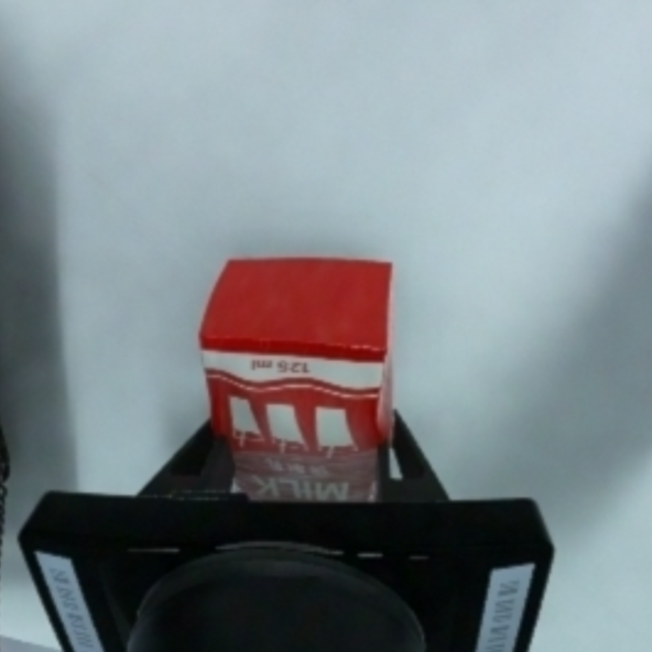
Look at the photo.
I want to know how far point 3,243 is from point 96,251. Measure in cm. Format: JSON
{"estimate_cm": 3.5}
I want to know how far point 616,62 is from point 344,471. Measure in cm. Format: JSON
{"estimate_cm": 14.5}
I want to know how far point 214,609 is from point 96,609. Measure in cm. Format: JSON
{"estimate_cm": 4.3}
